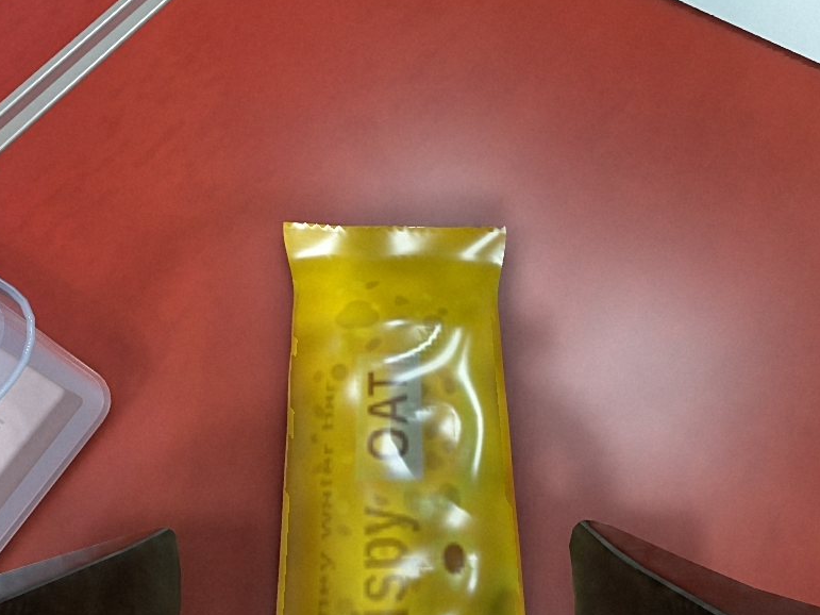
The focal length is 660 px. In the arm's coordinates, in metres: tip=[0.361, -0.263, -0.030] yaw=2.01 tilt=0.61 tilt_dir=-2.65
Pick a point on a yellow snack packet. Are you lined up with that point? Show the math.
Yellow snack packet: pixel (401, 586)
Going straight down, the gripper lands at: (386, 565)
Error right in the image ≈ 0.002 m
Error up in the image ≈ -0.003 m
Image right, in the arm's axes = (cos(yaw), sin(yaw)) = (cos(2.01), sin(2.01)) = (-0.425, 0.905)
Image up, in the arm's axes = (-sin(yaw), cos(yaw)) = (-0.905, -0.425)
Move = error right × image right + error up × image up = 0.002 × (-0.425, 0.905) + (-0.003) × (-0.905, -0.425) = (0.002, 0.003) m
New position = tip + move = (0.361, -0.263) + (0.002, 0.003) = (0.363, -0.260) m
Distance to move = √(0.002² + 0.003²) = 0.004 m
Lined up (within 0.02 m)? 0.004 < 0.02, so yes
